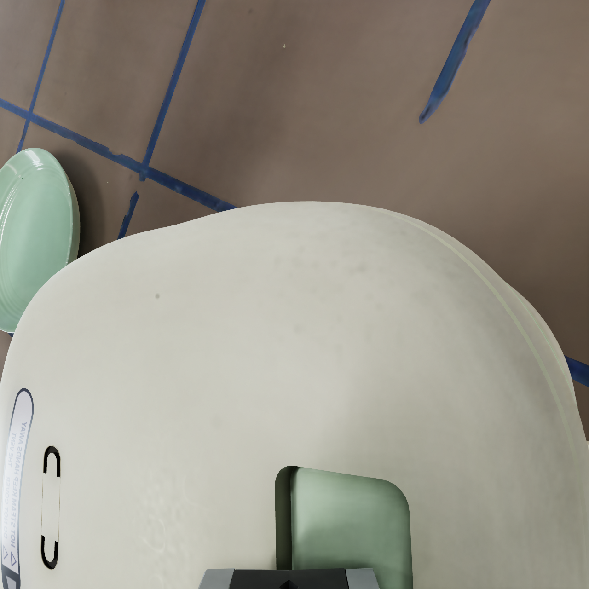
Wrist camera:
tool tip to pixel x=71, y=189 - 17.3 inches
fingertips → pixel x=433, y=41 - 11.8 inches
pixel x=523, y=31 vert. offset from the tool axis, wrist cam - up by 8.6 inches
pixel x=523, y=31 depth - 9.5 inches
